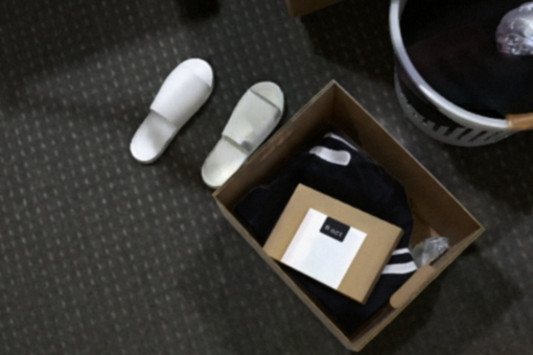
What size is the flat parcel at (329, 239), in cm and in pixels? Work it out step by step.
Physical size ≈ 23.7 cm
Edges: (281, 215), (384, 268)
Size in the image = √((384 - 281)² + (268 - 215)²) = 116 px
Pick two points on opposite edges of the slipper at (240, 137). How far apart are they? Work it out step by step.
Physical size ≈ 27.1 cm
Edges: (209, 186), (276, 84)
Size in the image = √((276 - 209)² + (186 - 84)²) = 122 px
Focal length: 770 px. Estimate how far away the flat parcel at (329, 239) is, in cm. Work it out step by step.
Depth = focal length · physical size / size in the image = 770 · 23.7 / 116 = 157.3 cm
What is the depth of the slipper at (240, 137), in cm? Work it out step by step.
Depth = focal length · physical size / size in the image = 770 · 27.1 / 122 = 171.0 cm
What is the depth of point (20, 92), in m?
1.814
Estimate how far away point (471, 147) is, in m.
1.649
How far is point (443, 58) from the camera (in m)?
1.339
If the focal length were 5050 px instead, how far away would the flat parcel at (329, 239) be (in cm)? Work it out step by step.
Depth = focal length · physical size / size in the image = 5050 · 23.7 / 116 = 1031.8 cm
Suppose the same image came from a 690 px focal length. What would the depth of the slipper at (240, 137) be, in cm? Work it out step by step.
Depth = focal length · physical size / size in the image = 690 · 27.1 / 122 = 153.3 cm
